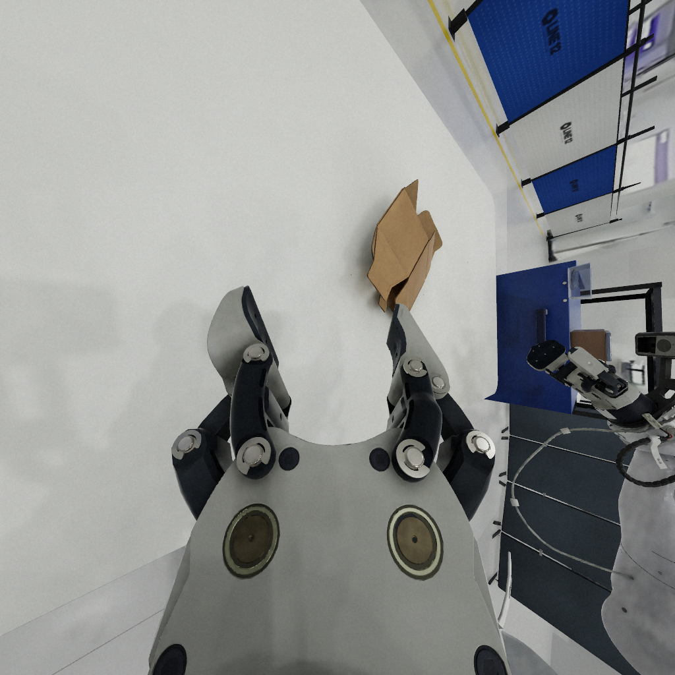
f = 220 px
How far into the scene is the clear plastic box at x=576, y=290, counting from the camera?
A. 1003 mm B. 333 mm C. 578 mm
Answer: C
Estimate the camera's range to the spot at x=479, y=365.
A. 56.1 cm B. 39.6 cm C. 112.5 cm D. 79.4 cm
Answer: A
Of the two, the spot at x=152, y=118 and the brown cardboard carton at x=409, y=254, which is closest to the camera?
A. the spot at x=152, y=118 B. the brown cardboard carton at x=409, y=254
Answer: A
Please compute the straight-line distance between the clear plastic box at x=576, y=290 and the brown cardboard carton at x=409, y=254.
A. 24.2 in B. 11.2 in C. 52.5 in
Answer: A
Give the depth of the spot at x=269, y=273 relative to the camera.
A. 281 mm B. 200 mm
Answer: B
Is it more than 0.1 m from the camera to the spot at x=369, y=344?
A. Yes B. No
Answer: A
